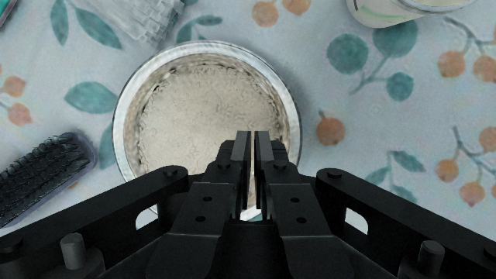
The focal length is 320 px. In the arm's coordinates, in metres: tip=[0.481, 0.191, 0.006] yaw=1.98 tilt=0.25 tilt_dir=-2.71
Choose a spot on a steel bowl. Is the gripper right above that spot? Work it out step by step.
Steel bowl: at (155, 70)
Going straight down, the gripper lands at: (253, 134)
Offset right in the image ≈ -0.069 m
Offset up in the image ≈ 0.045 m
Image right, in the arm's axes = (cos(yaw), sin(yaw)) = (cos(1.98), sin(1.98)) = (-0.398, 0.917)
Image up, in the arm's axes = (-sin(yaw), cos(yaw)) = (-0.917, -0.398)
Move = offset right * image right + offset up * image up = -0.069 * (-0.398, 0.917) + 0.045 * (-0.917, -0.398) = (-0.014, -0.081) m
Target = tip + move = (0.481, 0.191) + (-0.014, -0.081) = (0.467, 0.110) m
Length of the move = sqrt((-0.014)^2 + (-0.081)^2) = 0.082 m
Lined up (within 0.02 m)? 0.082 >= 0.02, so no
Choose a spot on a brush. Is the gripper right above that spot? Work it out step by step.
Brush: at (32, 180)
Going straight down, the gripper lands at: (253, 134)
Offset right in the image ≈ -0.165 m
Offset up in the image ≈ -0.037 m
Image right, in the arm's axes = (cos(yaw), sin(yaw)) = (cos(1.98), sin(1.98)) = (-0.398, 0.917)
Image up, in the arm's axes = (-sin(yaw), cos(yaw)) = (-0.917, -0.398)
Move = offset right * image right + offset up * image up = -0.165 * (-0.398, 0.917) + (-0.037) * (-0.917, -0.398) = (0.100, -0.137) m
Target = tip + move = (0.481, 0.191) + (0.100, -0.137) = (0.581, 0.054) m
Length of the move = sqrt(0.100^2 + (-0.137)^2) = 0.170 m
Lined up (within 0.02 m)? 0.170 >= 0.02, so no
